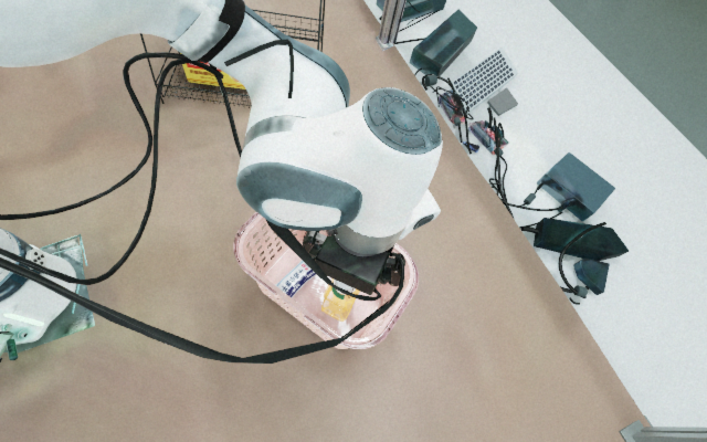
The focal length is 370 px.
<question>Roughly how much farther back than point (165,346) is point (223,114)? Answer in metres. Reply in plain English.</question>
<answer>The camera's distance to point (223,114) is greater than its distance to point (165,346) by 0.280 meters.</answer>
<question>dist point (394,104) to point (635,312)? Answer in metres. Reply in plain English.</question>
<answer>As the crow flies, point (394,104) to point (635,312) is 0.905 meters.</answer>
<question>Straight-line distance, point (328,124) to point (165,346)? Answer in metres. Reply in plain English.</question>
<answer>The real-world distance between point (328,124) and point (165,346) is approximately 0.588 meters.</answer>
<question>Which has more distance from the camera: point (394,104) or point (635,312)? Reply in plain English.</question>
<answer>As for point (635,312) and point (394,104), the farther away is point (635,312).</answer>
<question>Estimate how far point (371,134) lies from point (6,120) in the physical scene. Answer in metres. Reply in plain English.</question>
<answer>In the real scene, point (6,120) and point (371,134) are separated by 1.024 meters, point to point.</answer>
<question>What is the depth value of point (371,134)? Answer in metres. Reply in plain English.</question>
<answer>From the viewpoint of this photo, point (371,134) is 0.280 meters away.</answer>
